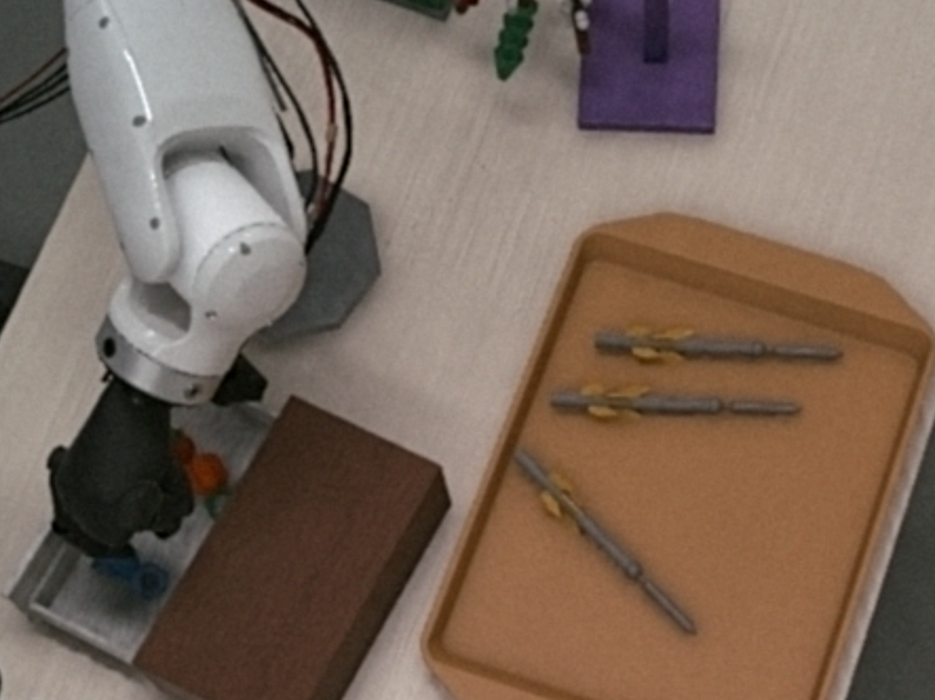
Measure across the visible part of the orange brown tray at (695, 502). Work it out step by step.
Physical size ~ 29.1 cm
Edges: (497, 440), (870, 564)
Apparent size = sqrt((870 - 497)**2 + (564 - 440)**2) = 393 px
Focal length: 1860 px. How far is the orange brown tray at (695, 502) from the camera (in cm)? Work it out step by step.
Depth = focal length * physical size / apparent size = 1860 * 29.1 / 393 = 137.7 cm
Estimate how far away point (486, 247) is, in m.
1.456
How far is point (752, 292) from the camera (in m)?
1.424
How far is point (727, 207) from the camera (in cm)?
146.4
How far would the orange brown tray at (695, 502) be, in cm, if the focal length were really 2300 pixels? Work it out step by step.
Depth = focal length * physical size / apparent size = 2300 * 29.1 / 393 = 170.3 cm
